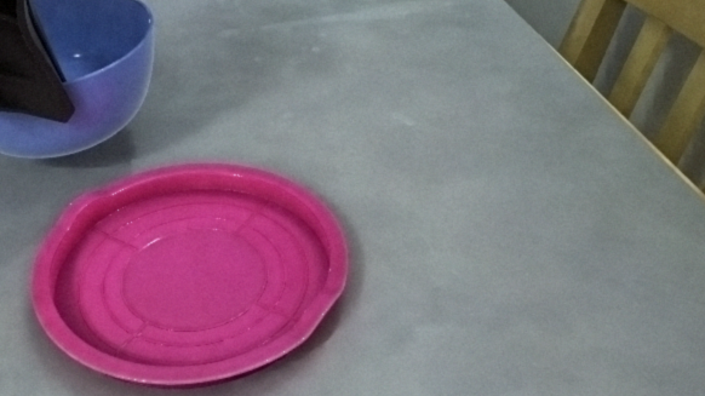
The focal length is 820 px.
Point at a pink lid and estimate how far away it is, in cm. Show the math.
Location: (248, 235)
Endpoints: (31, 276), (346, 276)
Apparent size = 346 - 31 = 315 px
Actual size ≈ 17.3 cm
Distance from the camera = focal length · actual size / apparent size = 820 · 17.3 / 315 = 45.0 cm
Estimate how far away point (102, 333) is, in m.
0.434
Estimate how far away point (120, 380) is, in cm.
40.9
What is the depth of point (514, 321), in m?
0.440
